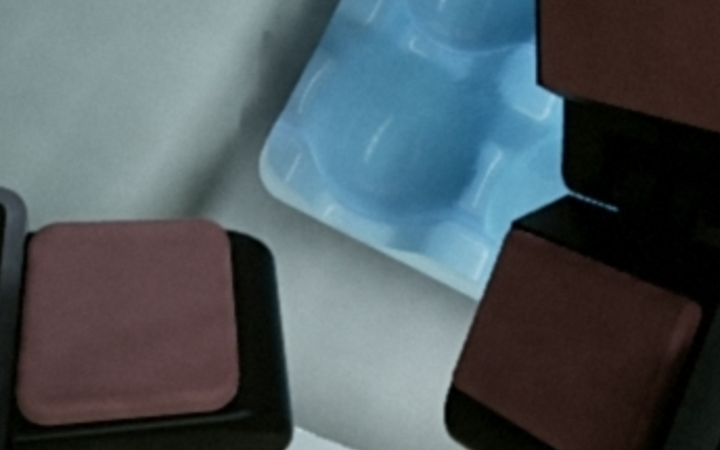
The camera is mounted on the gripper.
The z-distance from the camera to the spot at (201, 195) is 219mm.
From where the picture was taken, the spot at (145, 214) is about 215mm away.
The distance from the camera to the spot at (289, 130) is 192mm.
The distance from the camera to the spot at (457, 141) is 217mm.
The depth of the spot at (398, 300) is 225mm.
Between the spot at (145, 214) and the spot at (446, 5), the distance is 97mm.
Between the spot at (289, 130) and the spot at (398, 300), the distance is 57mm.
